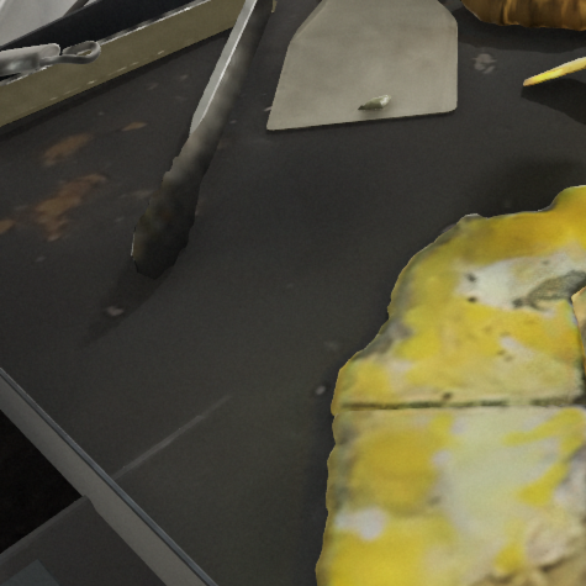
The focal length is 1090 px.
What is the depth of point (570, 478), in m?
0.388
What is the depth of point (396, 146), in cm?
57.5
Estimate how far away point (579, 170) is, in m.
0.533
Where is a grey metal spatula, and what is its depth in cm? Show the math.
Position in the image: (385, 52)
Edge pixels: (283, 65), (457, 65)
Apparent size = 457 - 283 = 174 px
Actual size ≈ 10.8 cm
Depth = focal length × actual size / apparent size = 1090 × 10.8 / 174 = 67.7 cm
